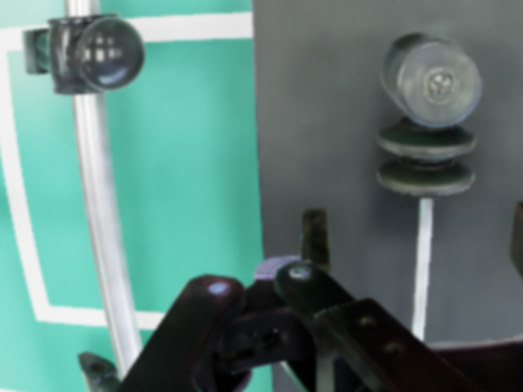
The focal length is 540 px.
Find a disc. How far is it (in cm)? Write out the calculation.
Pixel: (439, 148)
Edge pixels: (378, 133), (470, 149)
Apparent size = sqrt((470 - 378)^2 + (149 - 133)^2) = 93 px
Actual size ≈ 2.9 cm
Depth = focal length * actual size / apparent size = 540 * 2.9 / 93 = 16.8 cm
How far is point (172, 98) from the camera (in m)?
0.30
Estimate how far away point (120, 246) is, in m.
0.24
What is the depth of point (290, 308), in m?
0.11
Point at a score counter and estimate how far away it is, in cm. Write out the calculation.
Pixel: (426, 93)
Edge pixels: (401, 107), (462, 46)
Apparent size = sqrt((462 - 401)^2 + (107 - 46)^2) = 86 px
Actual size ≈ 2.5 cm
Depth = focal length * actual size / apparent size = 540 * 2.5 / 86 = 15.7 cm
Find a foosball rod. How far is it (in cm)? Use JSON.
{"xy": [105, 46], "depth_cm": 19.3}
